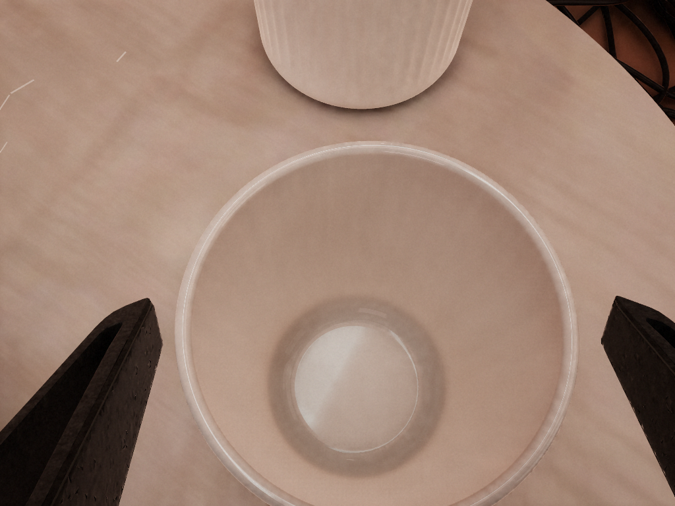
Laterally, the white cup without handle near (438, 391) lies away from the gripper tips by 2.4 cm right.
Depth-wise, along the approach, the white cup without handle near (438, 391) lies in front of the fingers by 3.4 cm.
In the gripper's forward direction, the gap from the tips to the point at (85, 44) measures 16.4 cm.
